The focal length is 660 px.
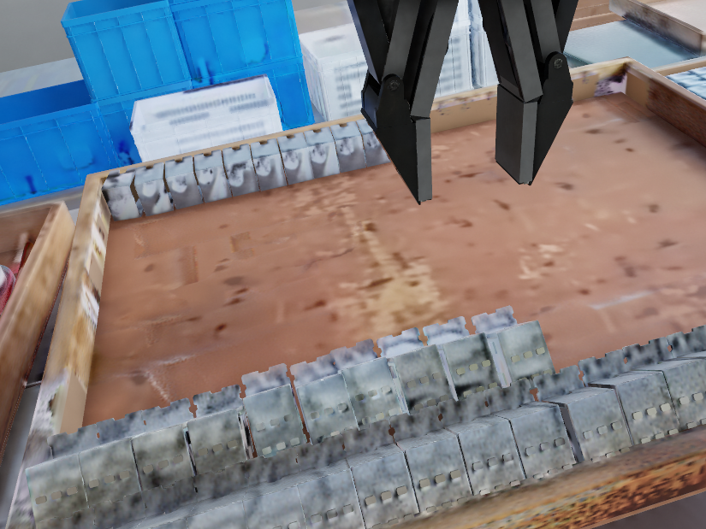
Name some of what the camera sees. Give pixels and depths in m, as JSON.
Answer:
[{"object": "notched rectangular block", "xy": [210, 173], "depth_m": 0.535}]

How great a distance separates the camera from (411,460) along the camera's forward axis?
268 mm

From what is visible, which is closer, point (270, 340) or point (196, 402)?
point (196, 402)

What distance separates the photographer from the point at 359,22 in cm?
23.8

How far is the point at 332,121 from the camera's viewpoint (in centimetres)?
57.8

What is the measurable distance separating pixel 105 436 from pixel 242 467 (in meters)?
0.078

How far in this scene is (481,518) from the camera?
0.849 feet

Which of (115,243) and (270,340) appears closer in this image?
(270,340)

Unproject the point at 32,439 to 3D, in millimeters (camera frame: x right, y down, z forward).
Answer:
(-155, 85, 327)

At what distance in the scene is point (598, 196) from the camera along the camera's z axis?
0.478 metres

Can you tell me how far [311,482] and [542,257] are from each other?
236 millimetres

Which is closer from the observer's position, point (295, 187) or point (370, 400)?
point (370, 400)

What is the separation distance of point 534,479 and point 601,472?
0.089 feet

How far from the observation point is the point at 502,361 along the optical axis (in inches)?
12.71

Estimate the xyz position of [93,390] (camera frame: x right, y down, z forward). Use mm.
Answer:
(-150, 73, 390)

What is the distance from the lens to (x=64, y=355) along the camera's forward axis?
0.375m

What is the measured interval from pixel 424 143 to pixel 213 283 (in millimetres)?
240

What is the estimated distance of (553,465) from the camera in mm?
271
